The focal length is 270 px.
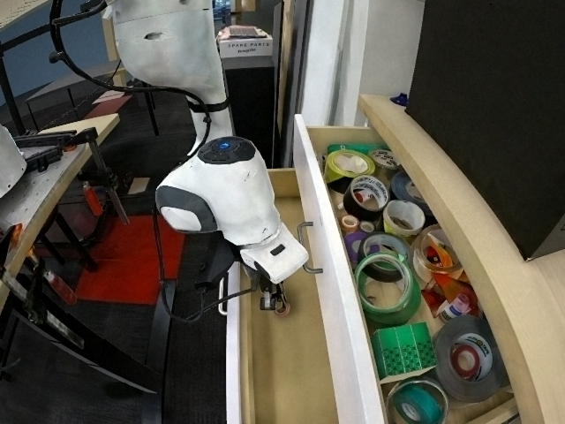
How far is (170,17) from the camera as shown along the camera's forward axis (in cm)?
18.8

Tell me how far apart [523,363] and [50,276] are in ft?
2.241

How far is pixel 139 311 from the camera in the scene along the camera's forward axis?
1.103 m

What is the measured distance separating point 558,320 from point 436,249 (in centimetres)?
26.7

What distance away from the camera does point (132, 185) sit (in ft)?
5.697

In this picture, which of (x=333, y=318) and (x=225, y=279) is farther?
(x=225, y=279)

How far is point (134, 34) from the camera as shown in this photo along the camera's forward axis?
190 millimetres

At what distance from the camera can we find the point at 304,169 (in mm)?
563

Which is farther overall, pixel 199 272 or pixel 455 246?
pixel 199 272

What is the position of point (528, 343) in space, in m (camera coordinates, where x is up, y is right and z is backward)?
(-0.146, 0.273, -0.187)

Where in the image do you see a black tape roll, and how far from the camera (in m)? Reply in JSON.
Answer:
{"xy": [353, 203], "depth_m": 0.508}

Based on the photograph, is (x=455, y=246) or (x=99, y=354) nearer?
(x=455, y=246)

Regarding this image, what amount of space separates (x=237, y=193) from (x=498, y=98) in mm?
402

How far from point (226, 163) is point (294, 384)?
0.411 meters

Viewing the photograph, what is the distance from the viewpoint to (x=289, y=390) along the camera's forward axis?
42.8 cm

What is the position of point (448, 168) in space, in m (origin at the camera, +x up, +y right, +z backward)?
(0.078, 0.295, -0.418)

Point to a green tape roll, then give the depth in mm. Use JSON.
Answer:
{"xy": [406, 271], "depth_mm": 365}

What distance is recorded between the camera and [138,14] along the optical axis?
176mm

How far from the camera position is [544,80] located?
196 millimetres
